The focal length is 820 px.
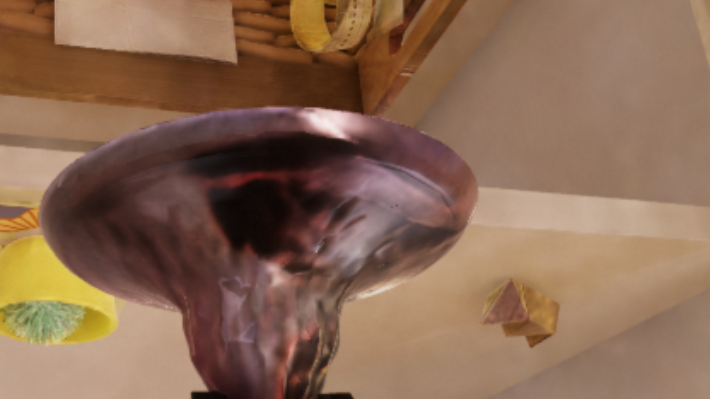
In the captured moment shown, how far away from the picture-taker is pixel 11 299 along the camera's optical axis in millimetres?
316

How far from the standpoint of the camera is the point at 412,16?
56.7 cm

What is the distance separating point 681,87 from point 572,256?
0.156m

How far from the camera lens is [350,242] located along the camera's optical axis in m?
0.168

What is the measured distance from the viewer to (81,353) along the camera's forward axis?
1.610 feet

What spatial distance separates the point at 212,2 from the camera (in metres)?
0.572

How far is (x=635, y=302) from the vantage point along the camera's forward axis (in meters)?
0.502

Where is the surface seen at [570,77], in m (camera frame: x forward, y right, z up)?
(0.630, 0.141, 0.080)

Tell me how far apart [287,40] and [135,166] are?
1.549 ft

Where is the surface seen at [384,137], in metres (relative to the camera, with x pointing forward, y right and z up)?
(0.152, 0.004, 0.010)

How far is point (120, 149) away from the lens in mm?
145

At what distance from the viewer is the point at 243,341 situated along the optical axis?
159 mm

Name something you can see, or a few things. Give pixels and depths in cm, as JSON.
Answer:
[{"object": "index card", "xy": [154, 31], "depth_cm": 55.7}, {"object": "dark purple candle holder", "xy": [284, 229], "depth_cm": 15.9}, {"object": "tape roll", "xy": [308, 29], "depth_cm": 59.5}]
